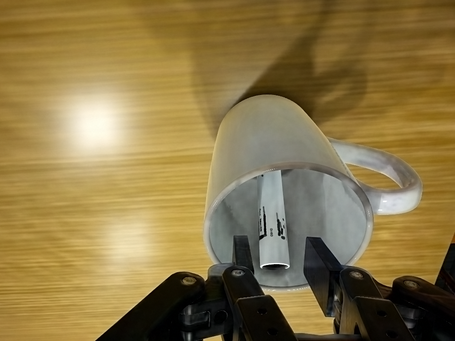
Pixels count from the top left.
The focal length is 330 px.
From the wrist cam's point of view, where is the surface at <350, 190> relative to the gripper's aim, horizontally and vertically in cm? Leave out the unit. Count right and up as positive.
(4.6, 2.8)
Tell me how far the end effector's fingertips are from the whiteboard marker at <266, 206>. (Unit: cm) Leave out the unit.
4.3
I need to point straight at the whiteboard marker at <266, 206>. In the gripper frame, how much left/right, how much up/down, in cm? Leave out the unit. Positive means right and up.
(0.1, 1.2)
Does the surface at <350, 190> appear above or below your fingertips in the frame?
Above.
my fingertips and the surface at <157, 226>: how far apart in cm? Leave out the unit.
18.5
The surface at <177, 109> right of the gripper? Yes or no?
No.
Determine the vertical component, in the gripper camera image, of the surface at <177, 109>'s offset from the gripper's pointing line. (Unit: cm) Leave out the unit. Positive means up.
7.3
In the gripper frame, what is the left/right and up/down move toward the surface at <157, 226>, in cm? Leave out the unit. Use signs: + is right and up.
(-9.2, -4.5)
